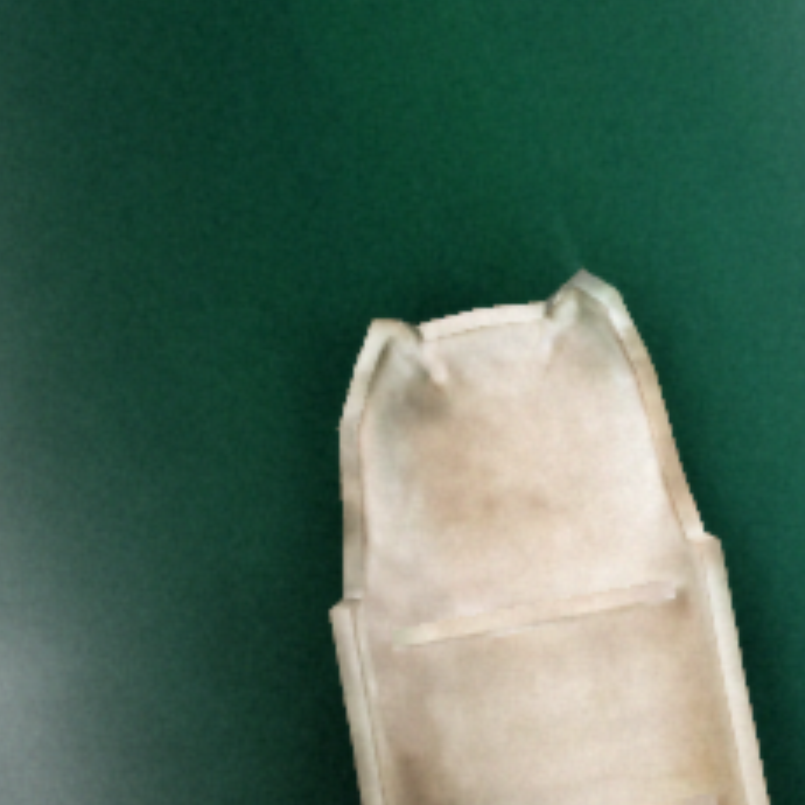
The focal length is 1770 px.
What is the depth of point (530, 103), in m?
0.162
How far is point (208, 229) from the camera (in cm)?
15.9
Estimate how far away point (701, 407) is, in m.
0.153
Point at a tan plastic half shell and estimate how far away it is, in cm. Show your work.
Pixel: (607, 589)
Edges: (339, 673), (730, 597)
Apparent size = √((730 − 339)² + (673 − 597)²) = 398 px
True size ≈ 3.0 cm
Depth = focal length × true size ÷ apparent size = 1770 × 3.0 ÷ 398 = 13.3 cm
